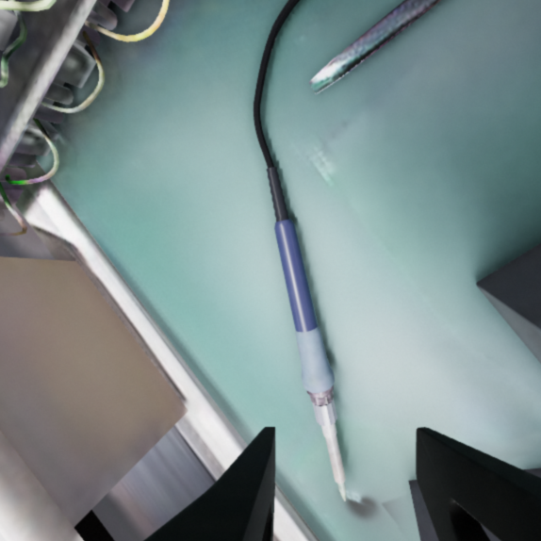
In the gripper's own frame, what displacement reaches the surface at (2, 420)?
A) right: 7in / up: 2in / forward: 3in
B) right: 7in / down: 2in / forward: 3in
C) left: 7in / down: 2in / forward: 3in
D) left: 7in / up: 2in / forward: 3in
C) left: 7in / down: 2in / forward: 3in
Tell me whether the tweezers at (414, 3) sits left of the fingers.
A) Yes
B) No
B) No
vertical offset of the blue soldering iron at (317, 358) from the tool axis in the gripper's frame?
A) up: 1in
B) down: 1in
B) down: 1in
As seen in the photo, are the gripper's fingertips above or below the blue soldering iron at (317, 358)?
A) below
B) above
A) below
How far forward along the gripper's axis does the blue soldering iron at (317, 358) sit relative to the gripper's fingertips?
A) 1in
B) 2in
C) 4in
C) 4in
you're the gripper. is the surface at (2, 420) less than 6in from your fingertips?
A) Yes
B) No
B) No
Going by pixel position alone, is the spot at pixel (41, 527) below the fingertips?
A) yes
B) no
A) yes
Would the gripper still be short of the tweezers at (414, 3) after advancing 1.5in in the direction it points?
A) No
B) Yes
B) Yes
